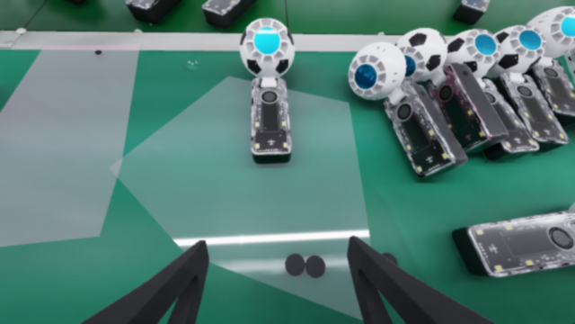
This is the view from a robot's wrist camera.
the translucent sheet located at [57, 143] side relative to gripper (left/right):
left
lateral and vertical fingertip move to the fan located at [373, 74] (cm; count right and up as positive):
[11.1, 7.7]
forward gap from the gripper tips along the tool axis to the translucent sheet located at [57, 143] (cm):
15.4
